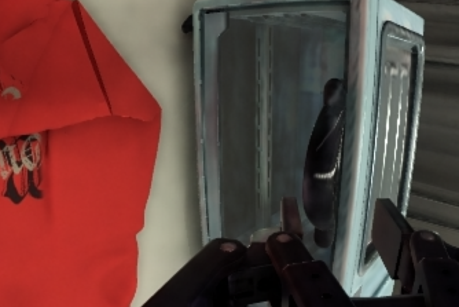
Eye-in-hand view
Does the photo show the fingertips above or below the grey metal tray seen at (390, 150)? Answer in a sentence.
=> In the photo, the fingertips are below the grey metal tray seen at (390, 150).
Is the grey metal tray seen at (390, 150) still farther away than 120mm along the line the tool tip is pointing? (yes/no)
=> Yes
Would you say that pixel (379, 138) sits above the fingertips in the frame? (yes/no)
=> Yes.
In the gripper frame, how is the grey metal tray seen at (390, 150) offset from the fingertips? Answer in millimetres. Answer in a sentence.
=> Move 93mm to the right, 21mm down and 195mm forward.
